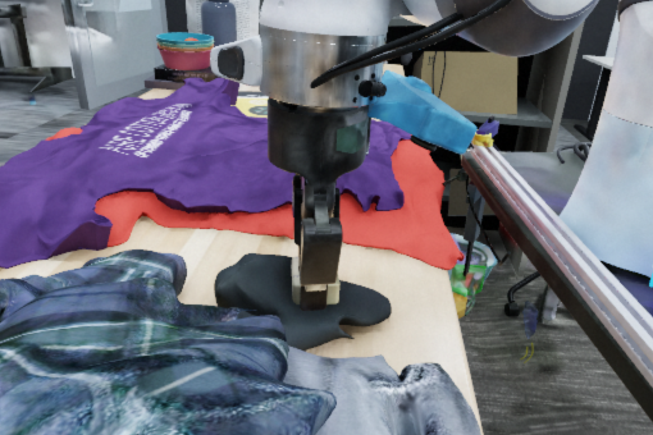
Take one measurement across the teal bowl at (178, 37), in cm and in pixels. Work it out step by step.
Physical size ≈ 12.6 cm
Edge pixels: (156, 38), (213, 38)
Apparent size = 213 − 156 = 57 px
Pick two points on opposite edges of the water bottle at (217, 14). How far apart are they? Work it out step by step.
Physical size ≈ 8.6 cm
Edge pixels: (201, 16), (235, 12)
Apparent size = √((235 − 201)² + (16 − 12)²) = 34 px
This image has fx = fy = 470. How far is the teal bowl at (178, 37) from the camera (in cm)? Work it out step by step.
Distance from the camera = focal length × physical size ÷ apparent size = 470 × 12.6 ÷ 57 = 103.9 cm
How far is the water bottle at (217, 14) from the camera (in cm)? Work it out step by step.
Distance from the camera = focal length × physical size ÷ apparent size = 470 × 8.6 ÷ 34 = 118.9 cm
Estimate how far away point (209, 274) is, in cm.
46.8
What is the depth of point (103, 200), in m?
0.53
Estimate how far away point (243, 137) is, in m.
0.77
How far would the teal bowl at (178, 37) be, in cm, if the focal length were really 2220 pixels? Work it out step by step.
Distance from the camera = focal length × physical size ÷ apparent size = 2220 × 12.6 ÷ 57 = 490.7 cm
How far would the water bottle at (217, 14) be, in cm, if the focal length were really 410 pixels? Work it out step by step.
Distance from the camera = focal length × physical size ÷ apparent size = 410 × 8.6 ÷ 34 = 103.7 cm
